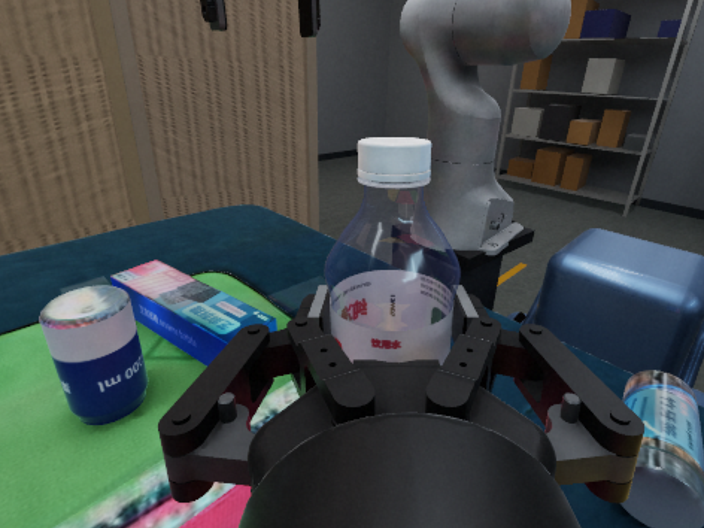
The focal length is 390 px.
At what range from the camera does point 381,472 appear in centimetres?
6.8

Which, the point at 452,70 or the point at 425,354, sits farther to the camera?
the point at 452,70

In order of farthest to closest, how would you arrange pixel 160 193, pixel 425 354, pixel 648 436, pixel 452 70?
1. pixel 160 193
2. pixel 452 70
3. pixel 648 436
4. pixel 425 354

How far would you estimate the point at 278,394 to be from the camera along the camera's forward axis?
36.4cm

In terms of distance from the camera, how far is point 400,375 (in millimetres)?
133

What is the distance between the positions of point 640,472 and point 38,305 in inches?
24.33

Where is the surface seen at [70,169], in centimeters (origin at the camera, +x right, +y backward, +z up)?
(-65.4, -95.1, 22.9)

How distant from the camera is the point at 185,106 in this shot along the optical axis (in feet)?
3.389

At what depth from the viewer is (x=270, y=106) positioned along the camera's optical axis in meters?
1.145

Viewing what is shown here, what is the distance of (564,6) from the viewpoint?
0.425m

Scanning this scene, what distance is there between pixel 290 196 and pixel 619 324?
3.311ft

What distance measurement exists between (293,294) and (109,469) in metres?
0.263

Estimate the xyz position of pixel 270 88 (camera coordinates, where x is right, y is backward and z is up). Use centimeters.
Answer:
(-23.1, -112.4, 51.9)

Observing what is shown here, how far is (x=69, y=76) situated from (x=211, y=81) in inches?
11.95

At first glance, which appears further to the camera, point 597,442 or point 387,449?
point 597,442

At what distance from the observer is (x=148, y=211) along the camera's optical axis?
1.092m

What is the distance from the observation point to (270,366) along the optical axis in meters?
0.162
